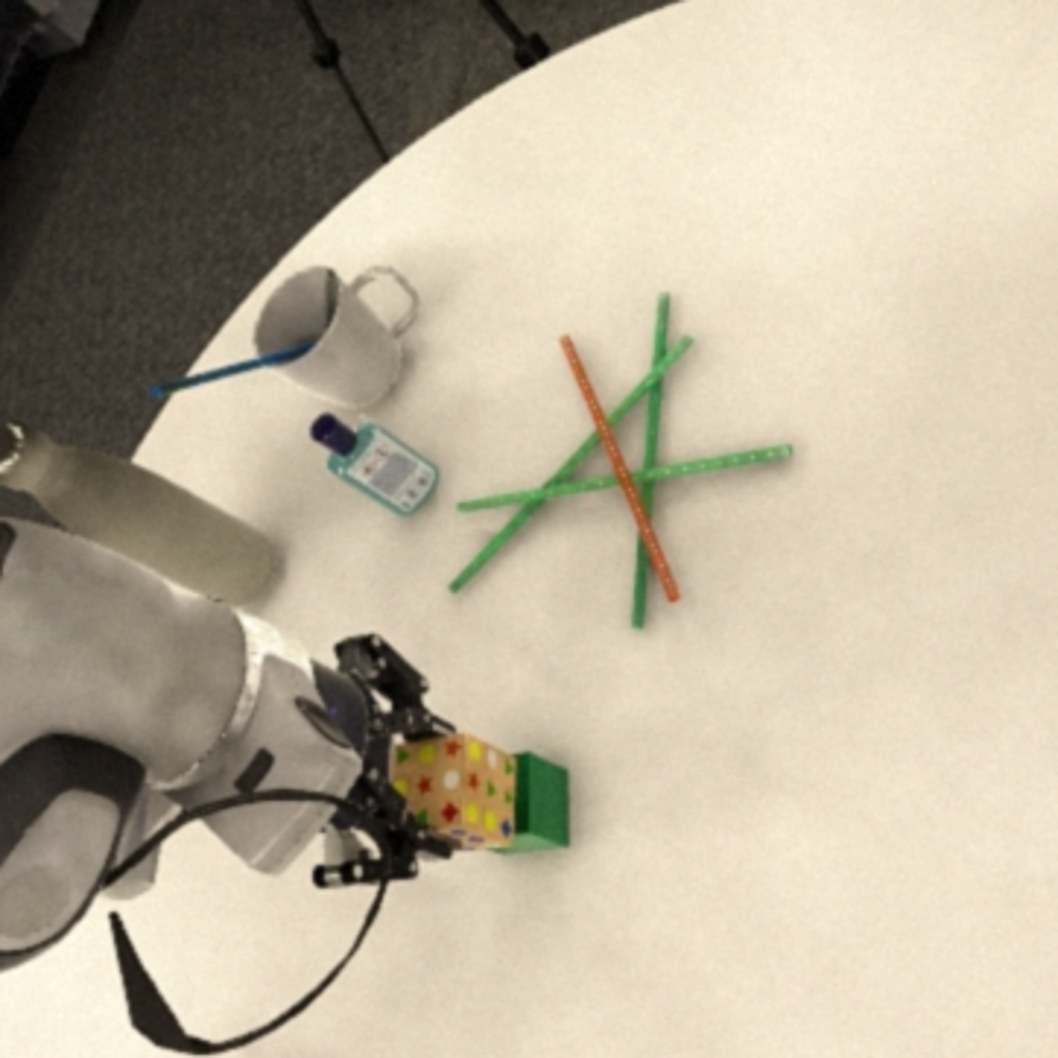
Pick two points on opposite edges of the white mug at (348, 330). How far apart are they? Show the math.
Real size: about 11.6 cm
Endpoints: (266, 300), (400, 349)
Size in the image = sqrt((400 - 266)^2 + (349 - 300)^2) = 143 px
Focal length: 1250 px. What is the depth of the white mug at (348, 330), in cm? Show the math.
Distance from the camera = focal length * real size / size in the image = 1250 * 11.6 / 143 = 101.4 cm
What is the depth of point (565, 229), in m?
1.003
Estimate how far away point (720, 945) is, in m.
0.705
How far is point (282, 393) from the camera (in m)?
1.120
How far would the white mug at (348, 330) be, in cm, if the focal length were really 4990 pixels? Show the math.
Distance from the camera = focal length * real size / size in the image = 4990 * 11.6 / 143 = 404.8 cm
